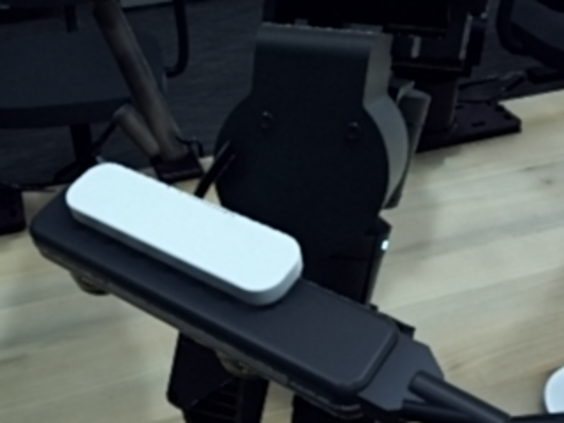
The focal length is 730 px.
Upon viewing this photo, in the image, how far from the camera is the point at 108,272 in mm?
212

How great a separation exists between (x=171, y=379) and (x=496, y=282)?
0.975 ft

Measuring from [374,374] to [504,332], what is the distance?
37.4 centimetres

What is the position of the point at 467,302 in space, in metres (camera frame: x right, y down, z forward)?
(0.137, 0.068, 0.551)

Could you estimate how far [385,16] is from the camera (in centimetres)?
29.9

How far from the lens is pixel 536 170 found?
709 millimetres

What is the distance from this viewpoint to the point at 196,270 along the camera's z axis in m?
0.201

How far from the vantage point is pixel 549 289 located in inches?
22.18

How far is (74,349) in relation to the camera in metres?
0.504

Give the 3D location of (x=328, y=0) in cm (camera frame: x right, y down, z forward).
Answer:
(1.8, -8.2, 29.7)

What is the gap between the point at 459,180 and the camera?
693 mm

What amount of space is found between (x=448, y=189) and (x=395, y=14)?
0.403m

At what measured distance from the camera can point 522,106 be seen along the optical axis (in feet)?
2.686

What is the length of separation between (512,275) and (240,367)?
418 millimetres

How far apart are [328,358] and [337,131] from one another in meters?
0.075

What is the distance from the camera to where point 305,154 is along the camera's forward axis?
0.230m

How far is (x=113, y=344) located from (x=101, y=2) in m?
0.307

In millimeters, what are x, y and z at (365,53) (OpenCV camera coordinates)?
(24, -45, 220)
